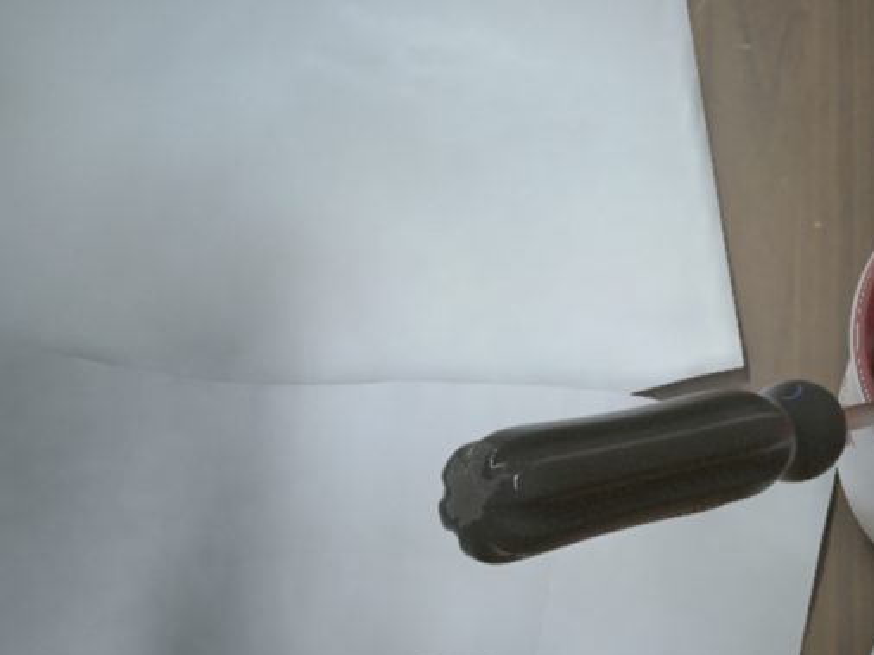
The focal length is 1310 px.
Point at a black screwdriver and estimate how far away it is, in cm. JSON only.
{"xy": [546, 498], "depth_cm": 20.1}
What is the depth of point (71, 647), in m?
0.39
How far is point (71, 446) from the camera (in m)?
0.41
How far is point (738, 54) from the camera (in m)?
0.44
